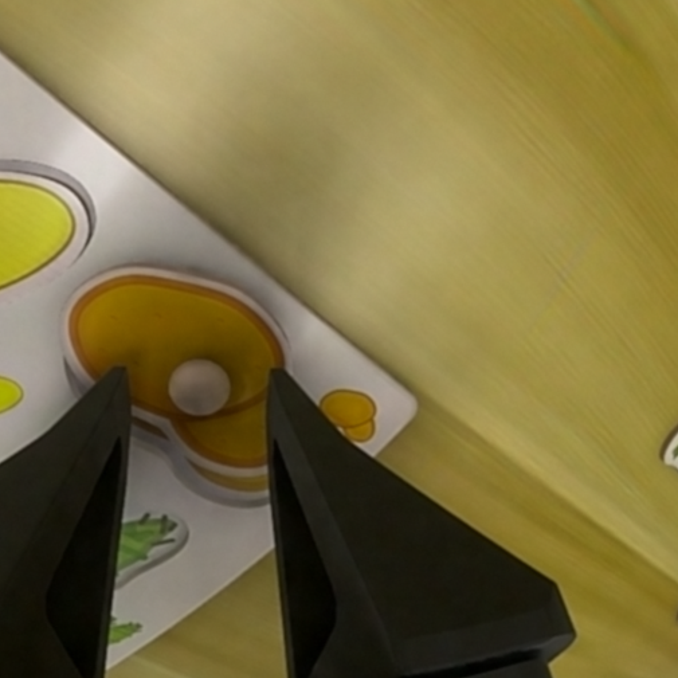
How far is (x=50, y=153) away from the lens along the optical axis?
10.6 centimetres

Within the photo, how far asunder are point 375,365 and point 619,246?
8.7cm

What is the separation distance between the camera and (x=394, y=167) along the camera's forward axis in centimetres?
13.3

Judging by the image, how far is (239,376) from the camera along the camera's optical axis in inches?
5.18

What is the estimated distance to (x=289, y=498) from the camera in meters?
0.103

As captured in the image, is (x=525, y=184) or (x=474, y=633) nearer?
(x=474, y=633)

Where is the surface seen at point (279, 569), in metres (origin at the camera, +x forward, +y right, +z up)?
(0.101, -0.009, -0.045)

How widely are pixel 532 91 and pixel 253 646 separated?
0.200 m

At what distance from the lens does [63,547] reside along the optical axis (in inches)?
2.46

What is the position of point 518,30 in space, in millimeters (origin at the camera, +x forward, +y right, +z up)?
(129, 53, 79)

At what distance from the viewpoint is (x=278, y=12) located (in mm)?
114

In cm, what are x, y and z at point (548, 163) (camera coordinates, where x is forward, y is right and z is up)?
(14.4, 6.0, 4.5)

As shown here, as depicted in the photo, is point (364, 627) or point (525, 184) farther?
point (525, 184)

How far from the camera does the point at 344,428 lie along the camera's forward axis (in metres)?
0.147

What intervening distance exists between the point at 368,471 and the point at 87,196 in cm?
8.9

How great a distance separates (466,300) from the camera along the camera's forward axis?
15.1cm

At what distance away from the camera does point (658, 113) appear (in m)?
0.148

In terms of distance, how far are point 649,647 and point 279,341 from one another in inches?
12.21
